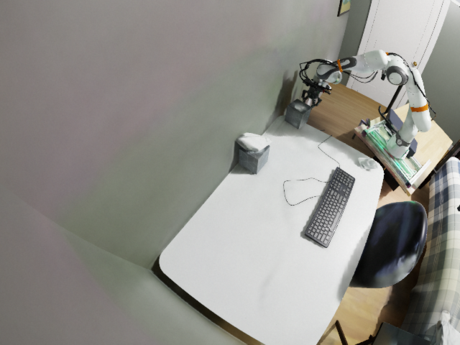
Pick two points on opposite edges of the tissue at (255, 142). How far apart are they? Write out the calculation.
Real size ≈ 15.6 cm
Endpoints: (236, 138), (267, 145)
Size in pixels = √((267 - 236)² + (145 - 138)²) = 32 px
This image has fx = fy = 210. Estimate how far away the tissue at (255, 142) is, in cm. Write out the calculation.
Distance from the camera = focal length · real size / size in pixels = 210 · 15.6 / 32 = 102.4 cm
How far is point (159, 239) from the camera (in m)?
0.815
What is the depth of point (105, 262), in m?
0.446
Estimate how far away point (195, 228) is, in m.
0.941
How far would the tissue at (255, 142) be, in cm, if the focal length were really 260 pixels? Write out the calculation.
Distance from the camera = focal length · real size / size in pixels = 260 · 15.6 / 32 = 126.8 cm
